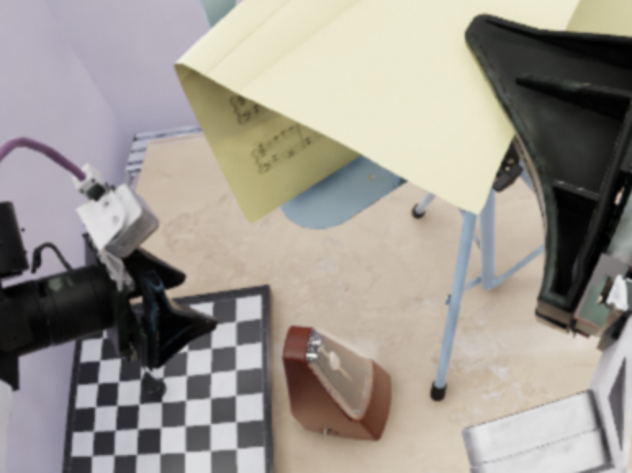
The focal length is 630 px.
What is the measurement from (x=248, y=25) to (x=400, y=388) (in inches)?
23.14

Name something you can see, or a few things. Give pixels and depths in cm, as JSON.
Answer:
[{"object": "yellow sheet music", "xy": [298, 53], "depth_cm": 26.5}, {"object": "brown wooden metronome", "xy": [320, 416], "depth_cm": 70.3}]

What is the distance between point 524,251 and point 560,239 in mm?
656

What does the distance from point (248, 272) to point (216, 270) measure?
5.0 centimetres

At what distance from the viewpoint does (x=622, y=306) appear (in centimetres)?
16.0

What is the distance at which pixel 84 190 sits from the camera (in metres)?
0.452

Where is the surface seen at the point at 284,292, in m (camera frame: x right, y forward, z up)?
(-0.045, 0.880, -0.078)

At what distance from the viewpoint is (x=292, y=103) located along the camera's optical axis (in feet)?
0.844

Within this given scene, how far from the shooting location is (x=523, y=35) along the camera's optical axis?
0.225 metres

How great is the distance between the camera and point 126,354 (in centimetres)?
51.7

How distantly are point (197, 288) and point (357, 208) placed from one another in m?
0.571

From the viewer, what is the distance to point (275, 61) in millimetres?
267

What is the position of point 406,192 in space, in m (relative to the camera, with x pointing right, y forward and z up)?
(0.134, 0.920, 0.065)

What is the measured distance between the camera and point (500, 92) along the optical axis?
0.216 metres

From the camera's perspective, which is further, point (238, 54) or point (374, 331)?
point (374, 331)

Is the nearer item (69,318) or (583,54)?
(583,54)

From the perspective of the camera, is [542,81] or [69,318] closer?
[542,81]

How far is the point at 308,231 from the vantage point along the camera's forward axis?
3.035ft
